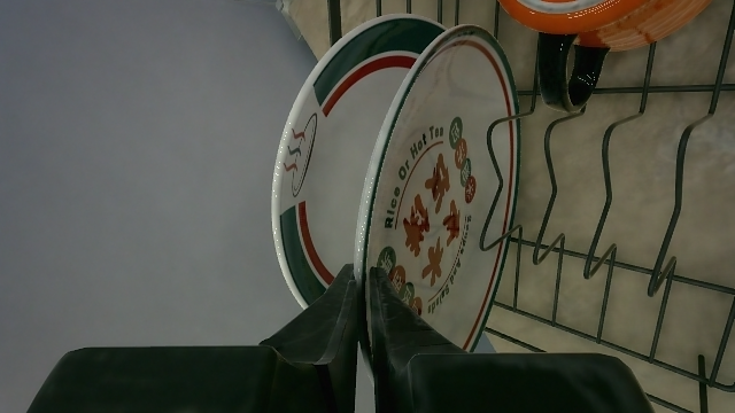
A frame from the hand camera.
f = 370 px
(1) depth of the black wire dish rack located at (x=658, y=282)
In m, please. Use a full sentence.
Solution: The depth of the black wire dish rack located at (x=658, y=282) is 0.187 meters.
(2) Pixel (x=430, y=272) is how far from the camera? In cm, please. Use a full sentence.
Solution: Along the camera's viewing axis, pixel (x=430, y=272) is 21.7 centimeters out.
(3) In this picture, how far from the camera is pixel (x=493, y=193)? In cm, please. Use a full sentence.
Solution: The camera sees pixel (x=493, y=193) at a depth of 27.2 centimeters.
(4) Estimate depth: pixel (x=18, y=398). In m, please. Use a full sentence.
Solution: Pixel (x=18, y=398) sits 0.190 meters from the camera.
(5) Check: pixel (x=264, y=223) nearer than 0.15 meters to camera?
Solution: no
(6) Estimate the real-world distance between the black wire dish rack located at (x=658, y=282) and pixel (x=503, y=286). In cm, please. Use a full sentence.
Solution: As the crow flies, the black wire dish rack located at (x=658, y=282) to pixel (x=503, y=286) is 14.8 centimeters.
